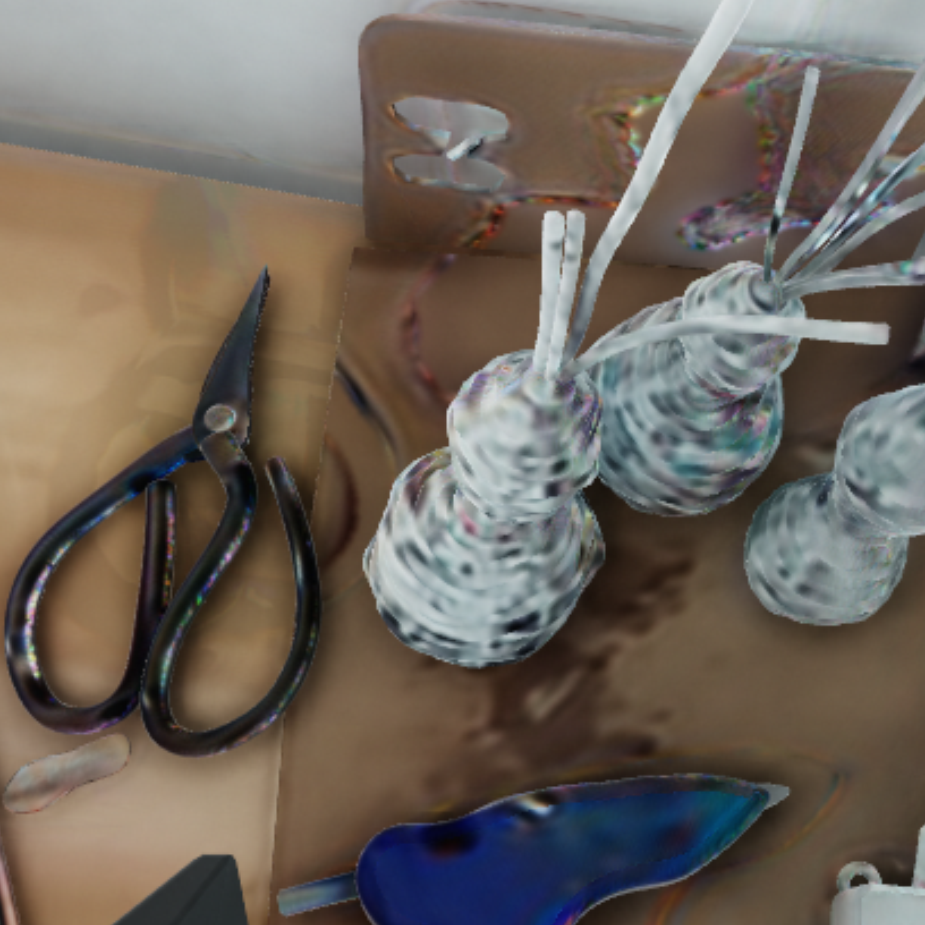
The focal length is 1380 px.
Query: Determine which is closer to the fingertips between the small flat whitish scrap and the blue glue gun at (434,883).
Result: The blue glue gun
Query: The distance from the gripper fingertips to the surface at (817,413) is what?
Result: About 347 mm
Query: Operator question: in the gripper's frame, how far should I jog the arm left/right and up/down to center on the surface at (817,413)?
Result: Right by 50 mm / down by 110 mm
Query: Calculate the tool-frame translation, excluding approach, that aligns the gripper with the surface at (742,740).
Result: Right by 22 mm / down by 177 mm
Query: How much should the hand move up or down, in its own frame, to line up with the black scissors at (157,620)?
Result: Down by 137 mm
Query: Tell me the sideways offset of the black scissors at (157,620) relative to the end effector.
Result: Left by 149 mm
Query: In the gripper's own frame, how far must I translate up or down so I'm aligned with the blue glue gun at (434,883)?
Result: Down by 177 mm
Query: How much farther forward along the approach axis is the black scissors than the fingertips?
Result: About 244 mm
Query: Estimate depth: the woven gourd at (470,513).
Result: About 368 mm
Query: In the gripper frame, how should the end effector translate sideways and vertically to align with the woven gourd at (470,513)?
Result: Left by 53 mm / down by 92 mm
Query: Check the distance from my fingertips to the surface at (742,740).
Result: About 298 mm
